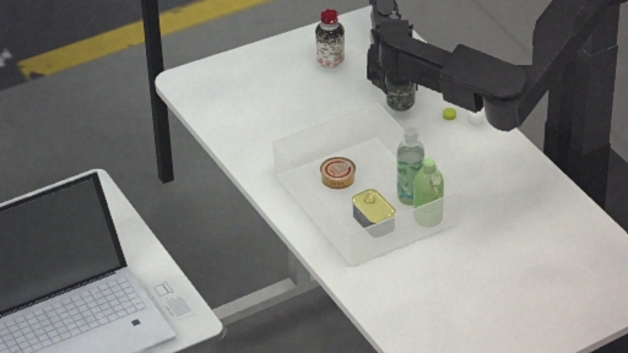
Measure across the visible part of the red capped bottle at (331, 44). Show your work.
Real size ≈ 6.5 cm
Edge pixels: (315, 44), (344, 44)
Size in pixels = 344 - 315 = 29 px
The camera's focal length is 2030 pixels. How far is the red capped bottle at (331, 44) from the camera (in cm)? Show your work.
Distance = focal length * real size / size in pixels = 2030 * 6.5 / 29 = 455.0 cm
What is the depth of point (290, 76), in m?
4.563
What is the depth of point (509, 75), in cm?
390.7
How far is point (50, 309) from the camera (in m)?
4.152
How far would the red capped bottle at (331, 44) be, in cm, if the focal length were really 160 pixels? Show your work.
Distance = focal length * real size / size in pixels = 160 * 6.5 / 29 = 35.9 cm
